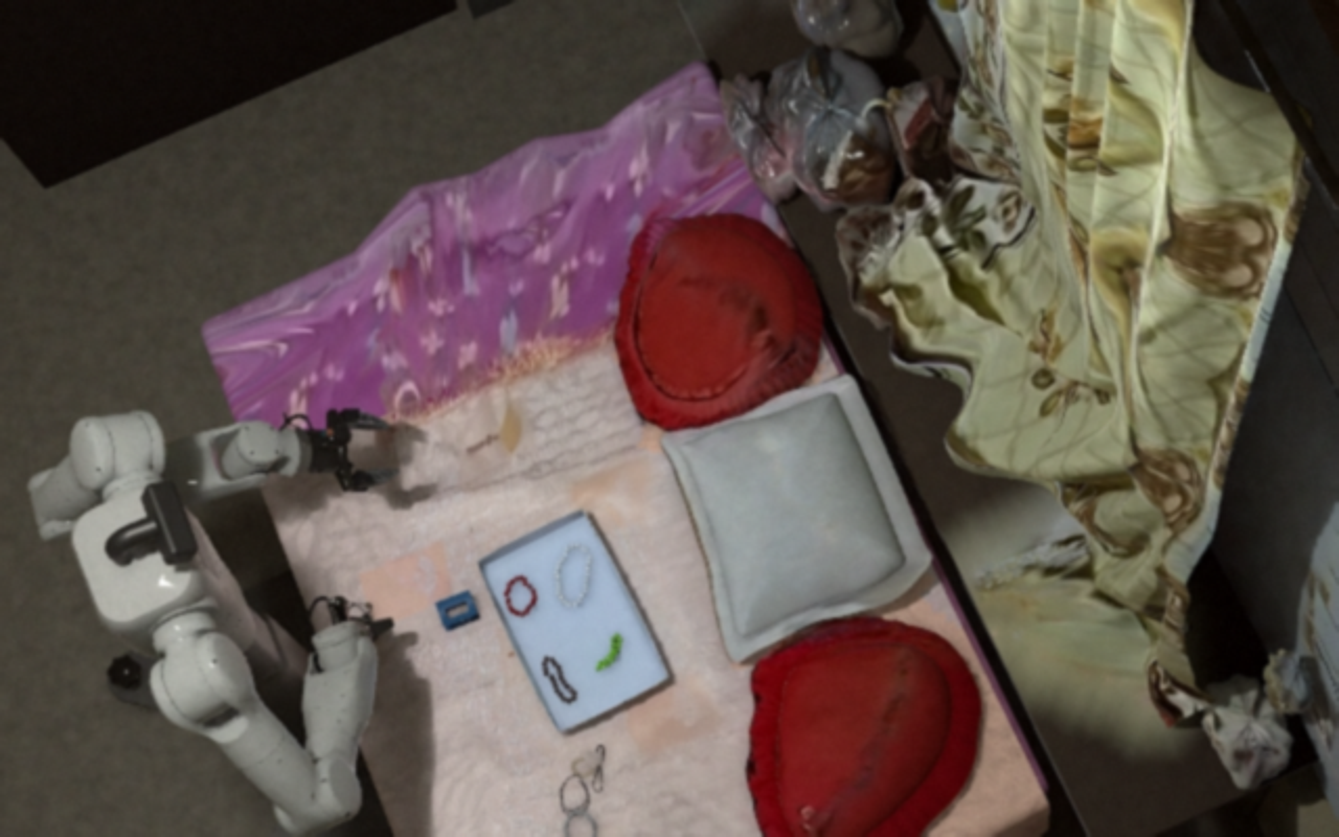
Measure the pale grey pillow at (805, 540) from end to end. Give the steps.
Physical size ≈ 40.6 cm
Edge pixels: (759, 406), (832, 616)
Size in the image = √((832 - 759)² + (616 - 406)²) = 222 px
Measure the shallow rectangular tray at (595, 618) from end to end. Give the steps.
Physical size ≈ 35.0 cm
Edge pixels: (527, 533), (614, 706)
Size in the image = √((614 - 527)² + (706 - 533)²) = 194 px
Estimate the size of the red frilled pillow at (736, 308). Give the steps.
Physical size ≈ 37.9 cm
Edge pixels: (613, 340), (815, 289)
Size in the image = √((815 - 613)² + (340 - 289)²) = 208 px
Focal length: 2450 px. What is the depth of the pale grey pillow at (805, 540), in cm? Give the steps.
Distance from the camera = focal length · physical size / size in the image = 2450 · 40.6 / 222 = 448.1 cm
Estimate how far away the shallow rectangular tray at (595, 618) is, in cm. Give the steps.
Distance from the camera = focal length · physical size / size in the image = 2450 · 35.0 / 194 = 442.0 cm
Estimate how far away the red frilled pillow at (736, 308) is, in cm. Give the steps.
Distance from the camera = focal length · physical size / size in the image = 2450 · 37.9 / 208 = 446.4 cm
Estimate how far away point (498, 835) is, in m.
4.199
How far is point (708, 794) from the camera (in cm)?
418.2
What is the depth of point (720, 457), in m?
4.281
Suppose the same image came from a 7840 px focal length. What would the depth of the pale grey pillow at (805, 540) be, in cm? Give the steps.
Distance from the camera = focal length · physical size / size in the image = 7840 · 40.6 / 222 = 1433.8 cm
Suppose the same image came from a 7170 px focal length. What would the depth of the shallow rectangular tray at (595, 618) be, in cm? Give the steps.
Distance from the camera = focal length · physical size / size in the image = 7170 · 35.0 / 194 = 1293.6 cm
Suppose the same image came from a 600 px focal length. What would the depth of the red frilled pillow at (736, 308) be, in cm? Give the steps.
Distance from the camera = focal length · physical size / size in the image = 600 · 37.9 / 208 = 109.3 cm
